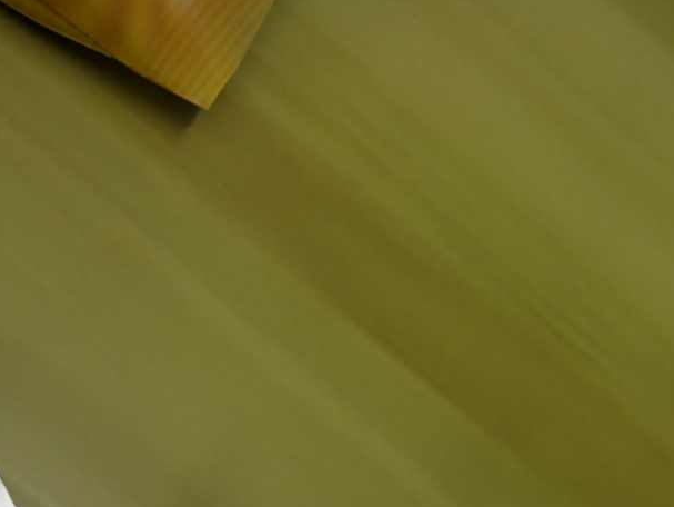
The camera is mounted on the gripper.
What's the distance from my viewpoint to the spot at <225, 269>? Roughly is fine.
0.28 m
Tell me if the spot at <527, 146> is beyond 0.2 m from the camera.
yes
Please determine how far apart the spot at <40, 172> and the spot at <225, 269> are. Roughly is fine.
0.05 m
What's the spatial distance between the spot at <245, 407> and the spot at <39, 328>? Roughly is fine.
0.05 m
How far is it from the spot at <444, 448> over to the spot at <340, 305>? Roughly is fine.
0.04 m
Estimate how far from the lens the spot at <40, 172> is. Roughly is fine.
0.27 m
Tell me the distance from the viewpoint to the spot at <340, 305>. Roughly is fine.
0.29 m
